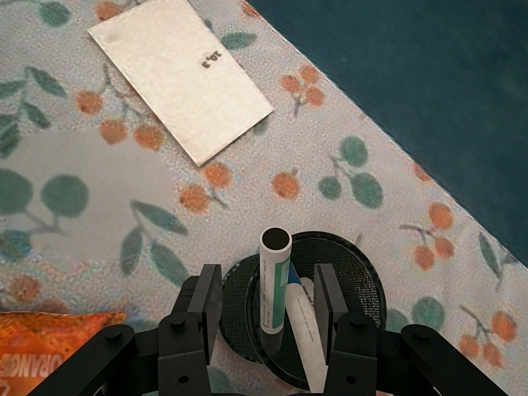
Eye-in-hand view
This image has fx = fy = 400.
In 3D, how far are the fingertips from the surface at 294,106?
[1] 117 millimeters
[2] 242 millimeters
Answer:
2
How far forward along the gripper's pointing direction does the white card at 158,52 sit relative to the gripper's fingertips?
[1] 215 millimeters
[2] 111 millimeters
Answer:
1
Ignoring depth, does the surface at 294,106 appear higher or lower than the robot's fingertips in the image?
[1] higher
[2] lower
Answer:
1
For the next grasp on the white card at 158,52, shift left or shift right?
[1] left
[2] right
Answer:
1
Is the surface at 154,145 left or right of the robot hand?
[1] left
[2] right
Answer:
1
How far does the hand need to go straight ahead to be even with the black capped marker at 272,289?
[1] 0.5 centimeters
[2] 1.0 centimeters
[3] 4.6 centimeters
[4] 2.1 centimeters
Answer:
3
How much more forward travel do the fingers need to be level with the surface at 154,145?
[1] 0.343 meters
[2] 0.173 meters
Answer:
2
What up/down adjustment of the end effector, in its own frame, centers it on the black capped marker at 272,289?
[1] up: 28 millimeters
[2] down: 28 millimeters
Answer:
2
